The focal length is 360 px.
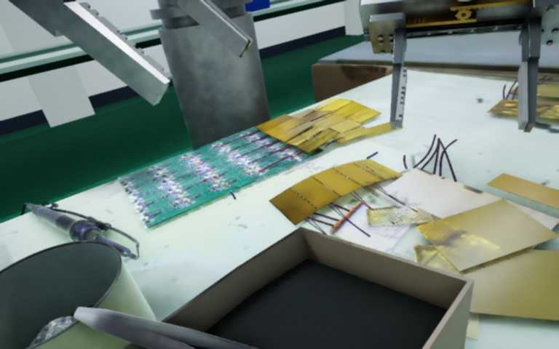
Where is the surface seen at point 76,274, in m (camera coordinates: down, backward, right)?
(0.068, -0.249, -0.139)

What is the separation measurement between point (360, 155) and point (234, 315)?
0.262 meters

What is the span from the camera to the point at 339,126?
47.6cm

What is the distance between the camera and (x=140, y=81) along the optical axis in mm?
139

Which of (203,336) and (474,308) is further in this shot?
(474,308)

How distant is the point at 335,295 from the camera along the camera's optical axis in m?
0.201

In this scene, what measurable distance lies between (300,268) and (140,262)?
0.154 m

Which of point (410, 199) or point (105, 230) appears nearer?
point (410, 199)

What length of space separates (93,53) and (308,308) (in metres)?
0.157

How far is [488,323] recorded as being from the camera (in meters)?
0.207

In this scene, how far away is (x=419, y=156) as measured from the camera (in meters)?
0.388

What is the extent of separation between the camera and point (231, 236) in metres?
0.316

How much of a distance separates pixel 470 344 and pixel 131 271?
0.804ft

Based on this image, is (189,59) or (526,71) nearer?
(526,71)

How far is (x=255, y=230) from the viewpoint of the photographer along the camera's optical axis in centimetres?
31.8

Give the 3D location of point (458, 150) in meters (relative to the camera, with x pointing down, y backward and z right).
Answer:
(-0.026, -0.387, 0.191)

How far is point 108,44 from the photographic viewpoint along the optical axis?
0.442 feet
